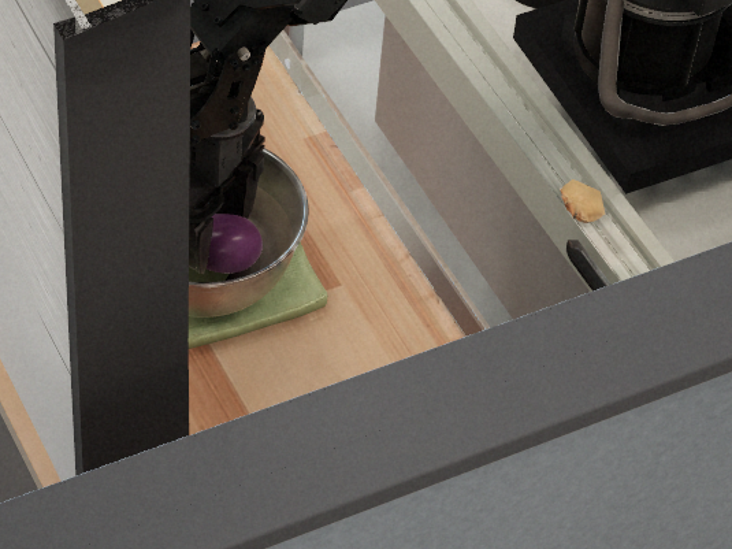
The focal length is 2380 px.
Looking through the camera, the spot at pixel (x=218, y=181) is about 133.7 centimetres away.
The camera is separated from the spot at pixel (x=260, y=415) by 106.9 centimetres.
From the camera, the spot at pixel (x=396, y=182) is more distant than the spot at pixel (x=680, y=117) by 52.1 centimetres.
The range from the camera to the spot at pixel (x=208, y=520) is 103.1 centimetres.
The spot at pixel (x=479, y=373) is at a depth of 109.3 centimetres.
